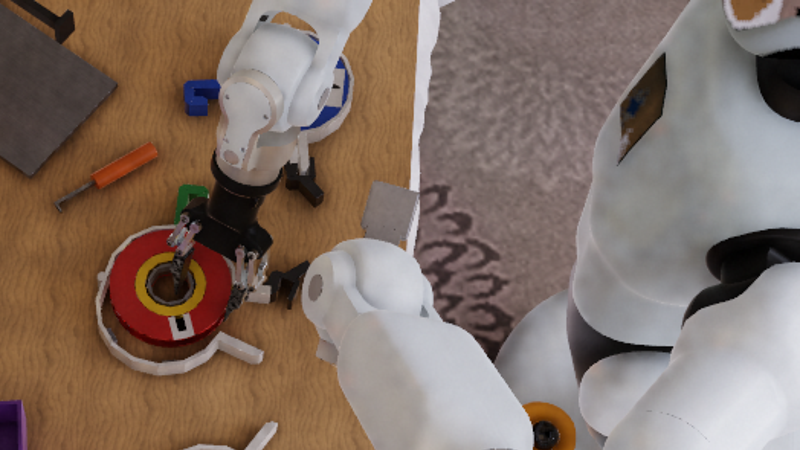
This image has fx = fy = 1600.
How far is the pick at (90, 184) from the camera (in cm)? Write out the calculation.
Actual size ≈ 12.4 cm
Endpoints: (55, 206), (153, 147)
Apparent size = sqrt((153 - 55)^2 + (206 - 147)^2) = 114 px
Depth = focal length * actual size / apparent size = 1600 * 12.4 / 114 = 174.0 cm
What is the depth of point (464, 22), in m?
2.666
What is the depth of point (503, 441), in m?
1.094
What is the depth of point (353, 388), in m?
1.192
